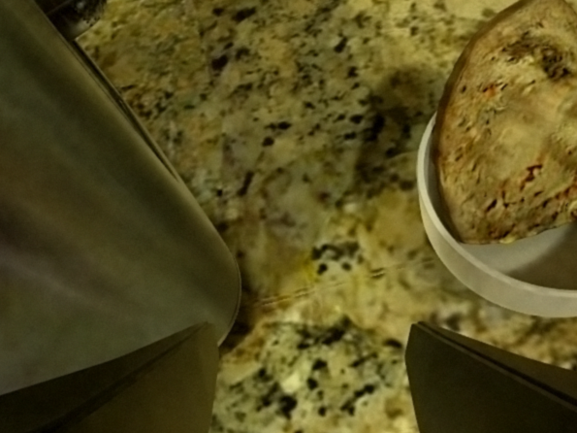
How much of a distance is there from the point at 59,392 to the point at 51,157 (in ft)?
0.291

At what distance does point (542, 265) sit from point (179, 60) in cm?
25.9

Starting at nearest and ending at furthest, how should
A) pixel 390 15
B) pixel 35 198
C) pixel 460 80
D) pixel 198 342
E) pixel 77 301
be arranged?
1. pixel 198 342
2. pixel 35 198
3. pixel 77 301
4. pixel 460 80
5. pixel 390 15

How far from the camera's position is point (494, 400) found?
0.205ft

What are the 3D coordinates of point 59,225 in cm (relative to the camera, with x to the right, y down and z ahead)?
(-5.9, 0.2, 13.5)

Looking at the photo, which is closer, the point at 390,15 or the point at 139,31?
the point at 390,15

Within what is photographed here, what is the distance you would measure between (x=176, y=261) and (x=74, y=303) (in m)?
0.041

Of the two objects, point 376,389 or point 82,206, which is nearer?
point 82,206

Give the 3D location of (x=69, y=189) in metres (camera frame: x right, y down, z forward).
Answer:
(-0.056, -0.007, 0.133)

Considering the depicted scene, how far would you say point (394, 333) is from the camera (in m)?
0.243

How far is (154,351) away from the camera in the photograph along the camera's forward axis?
0.233 ft

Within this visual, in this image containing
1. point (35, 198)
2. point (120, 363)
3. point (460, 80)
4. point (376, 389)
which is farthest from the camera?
point (376, 389)

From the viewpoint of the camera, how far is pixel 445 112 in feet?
0.686

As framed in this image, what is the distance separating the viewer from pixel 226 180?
305mm

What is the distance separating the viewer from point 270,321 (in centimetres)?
26.0

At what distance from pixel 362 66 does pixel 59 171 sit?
9.05 inches

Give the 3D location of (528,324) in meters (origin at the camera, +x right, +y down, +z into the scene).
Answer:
(0.108, 0.048, 0.231)

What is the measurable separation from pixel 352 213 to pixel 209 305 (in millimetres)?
97

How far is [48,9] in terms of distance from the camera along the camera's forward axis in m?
0.166

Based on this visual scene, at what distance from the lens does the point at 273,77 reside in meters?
0.332

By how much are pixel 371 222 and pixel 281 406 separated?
102 mm

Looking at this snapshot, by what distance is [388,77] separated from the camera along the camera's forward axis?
31.1 centimetres

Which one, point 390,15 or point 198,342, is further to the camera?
point 390,15
